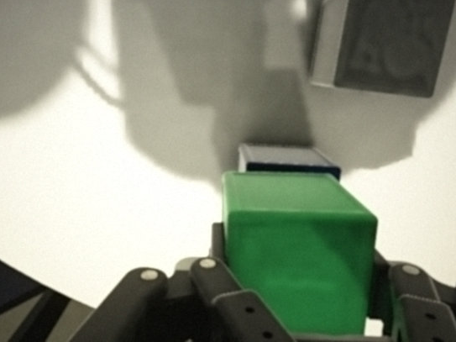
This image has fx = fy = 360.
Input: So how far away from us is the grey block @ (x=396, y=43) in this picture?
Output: 18.5 cm
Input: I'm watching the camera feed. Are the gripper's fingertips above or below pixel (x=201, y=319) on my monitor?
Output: above
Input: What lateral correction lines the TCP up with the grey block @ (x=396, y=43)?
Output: 6.2 cm right
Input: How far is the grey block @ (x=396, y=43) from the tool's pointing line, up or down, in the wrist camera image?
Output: 8.9 cm up
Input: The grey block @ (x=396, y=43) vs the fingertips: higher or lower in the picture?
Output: higher
